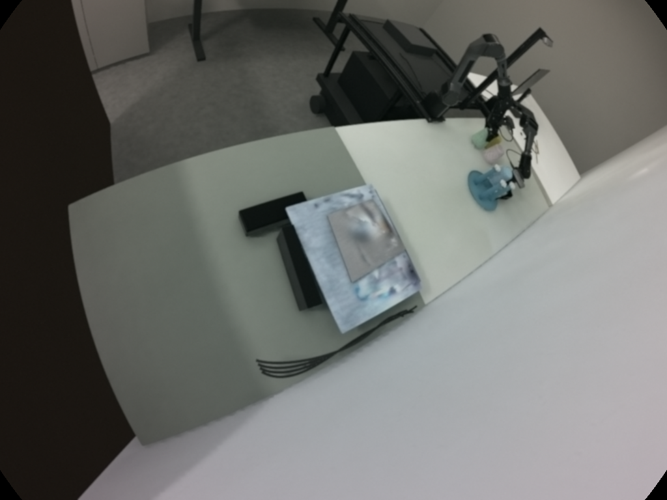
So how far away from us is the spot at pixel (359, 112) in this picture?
156 cm

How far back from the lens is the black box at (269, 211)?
61 cm

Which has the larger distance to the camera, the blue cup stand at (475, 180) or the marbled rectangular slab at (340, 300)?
the blue cup stand

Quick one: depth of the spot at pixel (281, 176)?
69 cm

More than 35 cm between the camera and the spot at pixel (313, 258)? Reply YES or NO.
YES

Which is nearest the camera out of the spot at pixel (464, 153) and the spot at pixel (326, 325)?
the spot at pixel (326, 325)

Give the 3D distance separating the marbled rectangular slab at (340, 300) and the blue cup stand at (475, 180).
79 cm

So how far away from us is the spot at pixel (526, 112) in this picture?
98 cm

